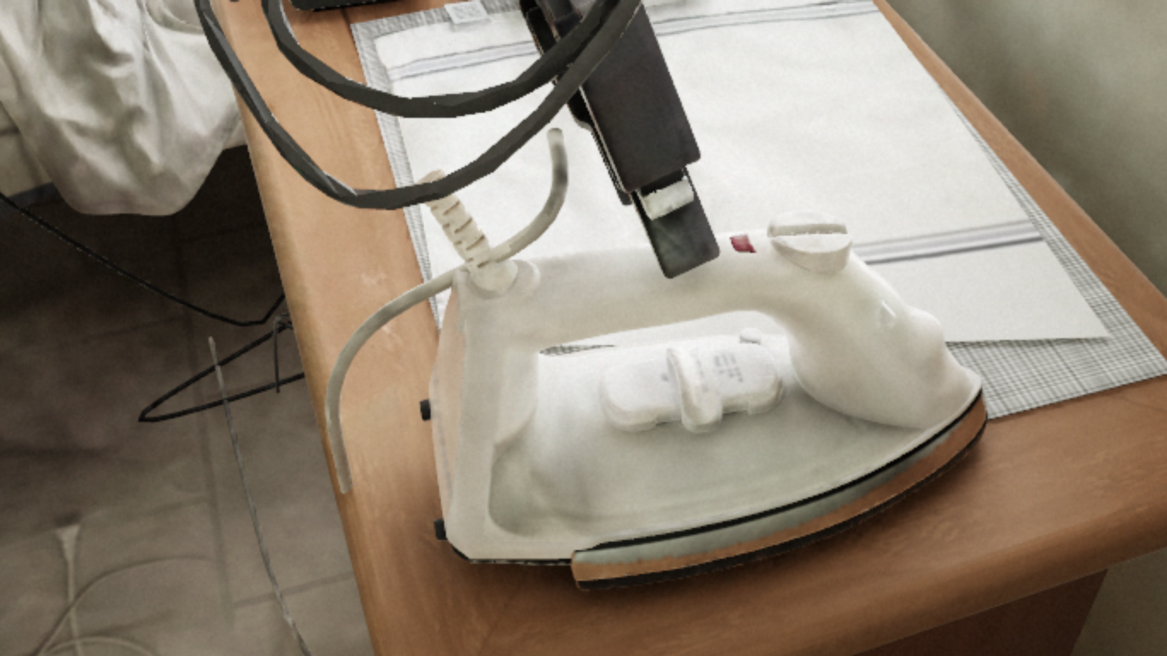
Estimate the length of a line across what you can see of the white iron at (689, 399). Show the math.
Real size ≈ 24.2 cm
Opposite edges: (429, 387), (987, 414)
Size in pixels = √((987 − 429)² + (414 − 387)²) = 559 px
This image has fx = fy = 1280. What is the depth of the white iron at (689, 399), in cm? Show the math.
Depth = focal length × real size / size in pixels = 1280 × 24.2 / 559 = 55.4 cm
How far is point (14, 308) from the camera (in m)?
1.62
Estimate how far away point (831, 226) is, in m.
0.49
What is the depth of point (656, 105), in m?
0.40
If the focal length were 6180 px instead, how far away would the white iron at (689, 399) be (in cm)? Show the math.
Depth = focal length × real size / size in pixels = 6180 × 24.2 / 559 = 267.5 cm
